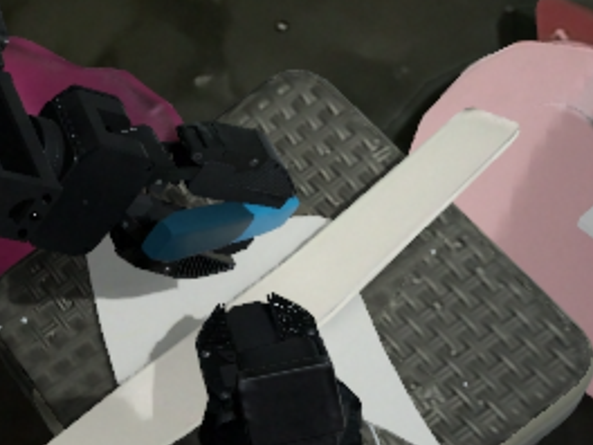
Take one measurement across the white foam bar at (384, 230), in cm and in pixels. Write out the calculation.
Physical span ≈ 4.6 cm
Endpoints: (358, 200), (402, 251)
Span in pixels = √((402 - 358)² + (251 - 200)²) = 67 px
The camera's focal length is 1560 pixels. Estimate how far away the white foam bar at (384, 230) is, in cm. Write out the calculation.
Distance = focal length · physical span / span in pixels = 1560 · 4.6 / 67 = 107.1 cm
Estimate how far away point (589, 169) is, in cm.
145.9
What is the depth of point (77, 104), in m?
0.868
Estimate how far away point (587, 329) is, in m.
1.402
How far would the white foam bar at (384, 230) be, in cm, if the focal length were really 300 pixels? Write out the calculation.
Distance = focal length · physical span / span in pixels = 300 · 4.6 / 67 = 20.6 cm
